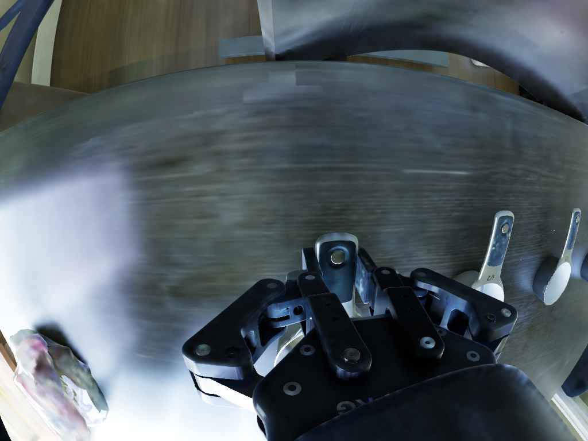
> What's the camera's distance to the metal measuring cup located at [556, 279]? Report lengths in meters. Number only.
0.234
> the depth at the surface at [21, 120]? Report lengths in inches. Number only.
14.7
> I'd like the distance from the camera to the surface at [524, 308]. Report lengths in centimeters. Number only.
25.3
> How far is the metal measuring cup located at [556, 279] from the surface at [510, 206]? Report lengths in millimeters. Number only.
175
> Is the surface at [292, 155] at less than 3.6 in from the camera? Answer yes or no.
no
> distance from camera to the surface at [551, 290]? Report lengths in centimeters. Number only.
23.5
